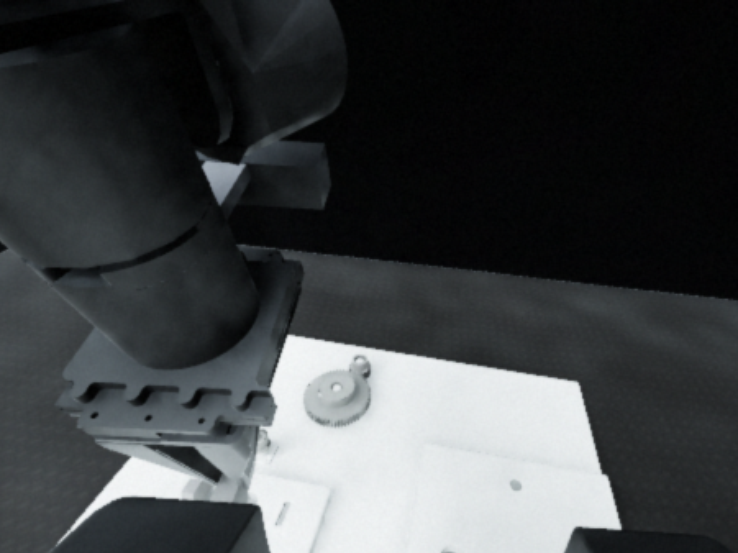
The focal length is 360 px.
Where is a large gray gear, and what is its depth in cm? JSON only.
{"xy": [343, 401], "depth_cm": 32.3}
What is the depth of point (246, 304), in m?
0.149
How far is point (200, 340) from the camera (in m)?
0.136
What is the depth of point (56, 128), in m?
0.075
